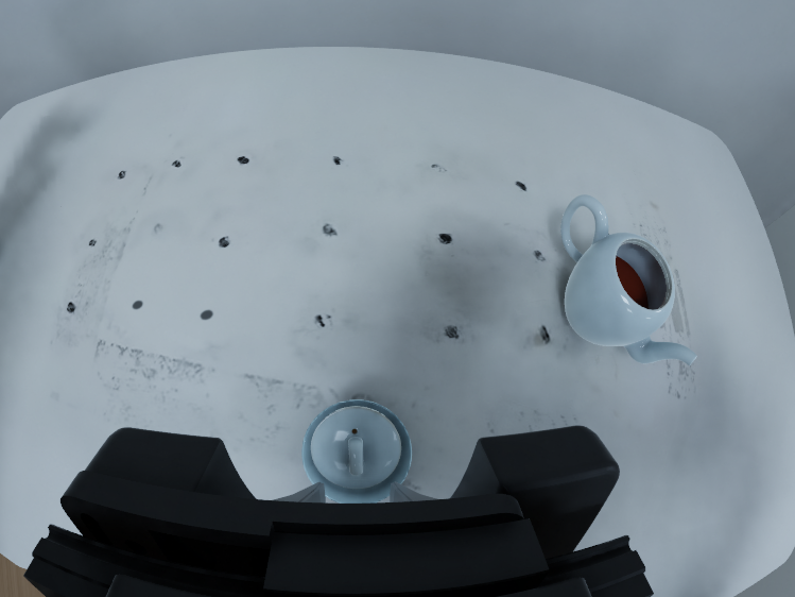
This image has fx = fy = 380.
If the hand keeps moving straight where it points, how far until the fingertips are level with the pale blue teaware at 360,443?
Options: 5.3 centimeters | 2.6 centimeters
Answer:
2.6 centimeters
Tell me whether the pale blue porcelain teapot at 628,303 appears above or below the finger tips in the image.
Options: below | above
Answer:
above
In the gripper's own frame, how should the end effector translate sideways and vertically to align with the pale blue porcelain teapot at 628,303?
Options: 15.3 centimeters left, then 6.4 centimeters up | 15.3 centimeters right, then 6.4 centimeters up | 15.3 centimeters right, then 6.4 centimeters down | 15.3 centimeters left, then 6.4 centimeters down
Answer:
15.3 centimeters right, then 6.4 centimeters up
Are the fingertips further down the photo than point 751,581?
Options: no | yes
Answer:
no
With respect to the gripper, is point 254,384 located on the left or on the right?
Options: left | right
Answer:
left
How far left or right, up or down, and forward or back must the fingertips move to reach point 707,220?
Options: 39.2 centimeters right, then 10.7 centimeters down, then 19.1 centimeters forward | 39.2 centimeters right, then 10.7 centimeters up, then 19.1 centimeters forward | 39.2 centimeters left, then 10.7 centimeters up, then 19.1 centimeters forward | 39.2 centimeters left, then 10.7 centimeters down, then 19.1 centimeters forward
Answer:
39.2 centimeters right, then 10.7 centimeters up, then 19.1 centimeters forward
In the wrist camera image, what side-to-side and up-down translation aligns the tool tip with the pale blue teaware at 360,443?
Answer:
0.1 centimeters right, then 0.4 centimeters up
